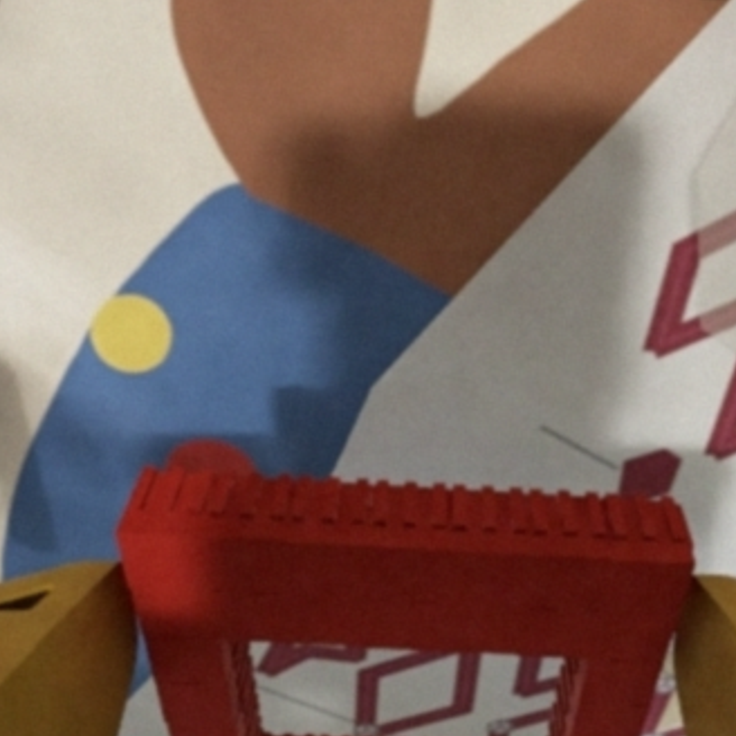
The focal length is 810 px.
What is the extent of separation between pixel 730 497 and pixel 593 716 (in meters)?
0.08

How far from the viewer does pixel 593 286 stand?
13.5cm

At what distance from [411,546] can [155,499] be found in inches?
1.06

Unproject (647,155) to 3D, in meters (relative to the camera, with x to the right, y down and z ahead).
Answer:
(0.044, -0.033, 0.119)

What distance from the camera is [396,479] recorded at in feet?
0.55

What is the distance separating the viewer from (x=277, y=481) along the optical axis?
90 mm

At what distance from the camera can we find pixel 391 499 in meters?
0.09

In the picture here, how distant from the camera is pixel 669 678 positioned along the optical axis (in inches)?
8.14

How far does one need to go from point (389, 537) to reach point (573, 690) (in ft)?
0.12

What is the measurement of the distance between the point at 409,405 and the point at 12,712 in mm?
94

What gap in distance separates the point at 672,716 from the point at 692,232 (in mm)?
146

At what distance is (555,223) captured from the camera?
128 millimetres

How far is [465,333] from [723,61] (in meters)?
0.06

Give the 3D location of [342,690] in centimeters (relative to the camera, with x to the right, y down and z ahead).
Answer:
(-0.5, 8.0, 21.6)

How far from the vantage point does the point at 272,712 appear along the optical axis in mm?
224

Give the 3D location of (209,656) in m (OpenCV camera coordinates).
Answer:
(-0.017, 0.031, 0.097)

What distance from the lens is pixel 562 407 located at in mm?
153

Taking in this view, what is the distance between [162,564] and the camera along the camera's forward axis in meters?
0.09
